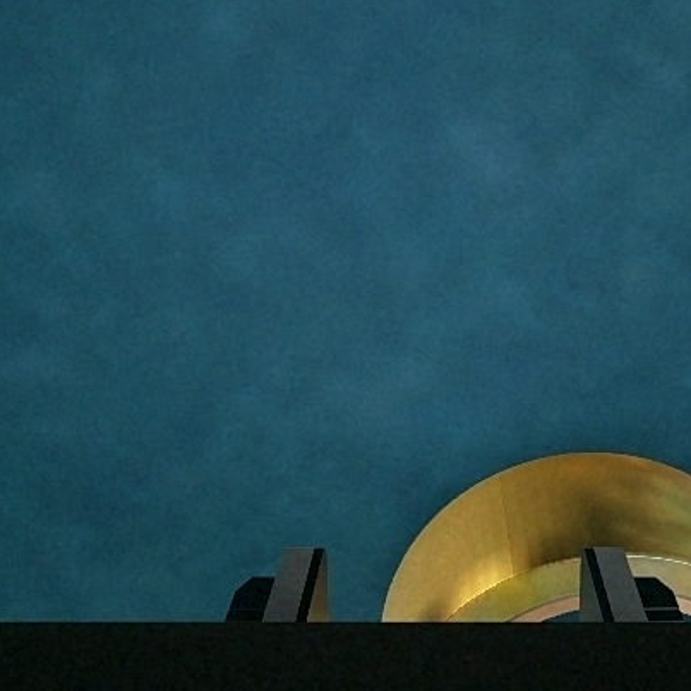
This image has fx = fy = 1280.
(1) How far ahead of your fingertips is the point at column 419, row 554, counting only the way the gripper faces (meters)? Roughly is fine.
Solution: 0.07 m
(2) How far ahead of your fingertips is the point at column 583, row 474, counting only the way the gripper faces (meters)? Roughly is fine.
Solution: 0.07 m
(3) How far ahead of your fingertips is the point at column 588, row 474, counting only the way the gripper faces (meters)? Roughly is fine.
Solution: 0.07 m
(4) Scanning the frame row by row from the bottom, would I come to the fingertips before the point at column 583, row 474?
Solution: yes
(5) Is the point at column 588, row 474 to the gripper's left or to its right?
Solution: right
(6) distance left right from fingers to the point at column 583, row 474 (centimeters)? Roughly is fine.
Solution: 3 cm to the right
